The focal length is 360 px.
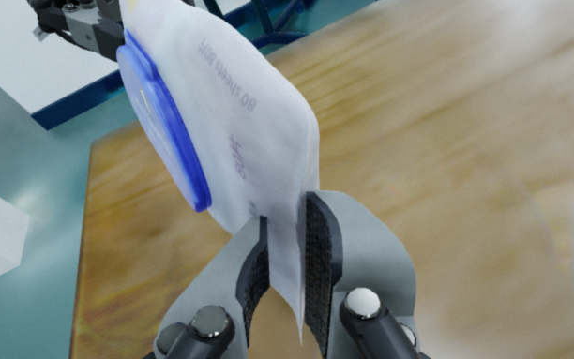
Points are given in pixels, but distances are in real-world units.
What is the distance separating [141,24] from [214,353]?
0.148 meters

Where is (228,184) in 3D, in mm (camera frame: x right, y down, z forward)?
(-23, 2, 146)

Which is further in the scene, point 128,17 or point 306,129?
point 128,17

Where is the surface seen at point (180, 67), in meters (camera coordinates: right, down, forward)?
(-0.041, -0.043, 0.141)

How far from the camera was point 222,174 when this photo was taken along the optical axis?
14.8 centimetres

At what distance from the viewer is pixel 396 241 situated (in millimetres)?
86

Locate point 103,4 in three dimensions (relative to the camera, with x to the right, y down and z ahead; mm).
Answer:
(-136, -130, 271)

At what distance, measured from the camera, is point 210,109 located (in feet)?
0.415

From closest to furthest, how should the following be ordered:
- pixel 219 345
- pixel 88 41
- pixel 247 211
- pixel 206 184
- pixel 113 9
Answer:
pixel 219 345 → pixel 247 211 → pixel 206 184 → pixel 88 41 → pixel 113 9

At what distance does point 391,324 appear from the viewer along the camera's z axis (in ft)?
0.236

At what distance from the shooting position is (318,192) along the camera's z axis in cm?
10.0

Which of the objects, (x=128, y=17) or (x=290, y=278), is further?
(x=128, y=17)

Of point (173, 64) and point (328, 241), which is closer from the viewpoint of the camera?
point (328, 241)

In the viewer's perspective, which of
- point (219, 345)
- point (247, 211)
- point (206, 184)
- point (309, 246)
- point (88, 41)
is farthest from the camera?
point (88, 41)

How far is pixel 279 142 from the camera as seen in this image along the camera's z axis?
0.339 ft

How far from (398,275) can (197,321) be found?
0.047 meters

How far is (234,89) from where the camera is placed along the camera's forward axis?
0.111m

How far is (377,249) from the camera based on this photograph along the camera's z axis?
85 mm

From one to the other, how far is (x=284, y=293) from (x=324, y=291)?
0.058m

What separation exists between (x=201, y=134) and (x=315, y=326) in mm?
85

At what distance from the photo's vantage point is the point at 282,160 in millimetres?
105

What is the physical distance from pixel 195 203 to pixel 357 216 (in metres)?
0.105

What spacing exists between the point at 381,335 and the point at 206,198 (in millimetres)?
125
